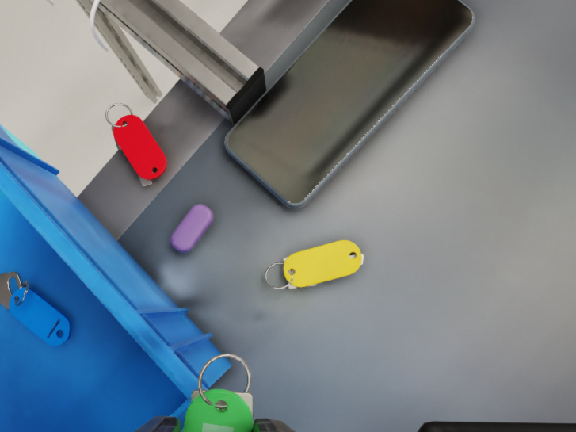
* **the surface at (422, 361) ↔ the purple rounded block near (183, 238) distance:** 16.4 centimetres
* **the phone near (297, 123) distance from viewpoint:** 30.4 centimetres
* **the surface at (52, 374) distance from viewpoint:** 28.2 centimetres
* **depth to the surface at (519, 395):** 28.2 centimetres
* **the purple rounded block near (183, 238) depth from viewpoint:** 29.3 centimetres
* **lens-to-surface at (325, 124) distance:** 30.3 centimetres
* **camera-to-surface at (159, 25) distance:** 29.5 centimetres
